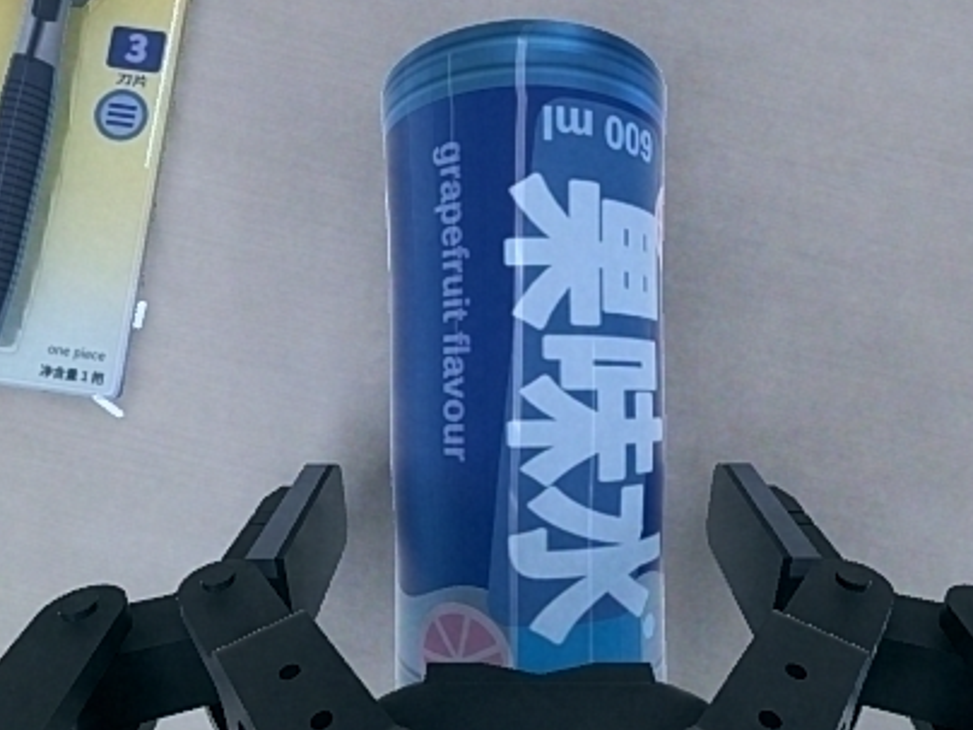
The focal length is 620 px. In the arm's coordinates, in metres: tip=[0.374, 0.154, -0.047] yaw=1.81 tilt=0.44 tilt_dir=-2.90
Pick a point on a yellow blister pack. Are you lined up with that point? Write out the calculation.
Yellow blister pack: at (32, 145)
Spot straight below the gripper: (524, 476)
Offset right in the image ≈ -0.138 m
Offset up in the image ≈ 0.093 m
Image right, in the arm's axes = (cos(yaw), sin(yaw)) = (cos(1.81), sin(1.81)) = (-0.237, 0.972)
Image up, in the arm's axes = (-sin(yaw), cos(yaw)) = (-0.972, -0.237)
Move = offset right × image right + offset up × image up = -0.138 × (-0.237, 0.972) + 0.093 × (-0.972, -0.237) = (-0.058, -0.156) m
Target = tip + move = (0.374, 0.154) + (-0.058, -0.156) = (0.316, -0.002) m
Distance to move = √((-0.058)² + (-0.156)²) = 0.166 m
Lined up (within 0.02 m)? 0.166 ≥ 0.02, so no
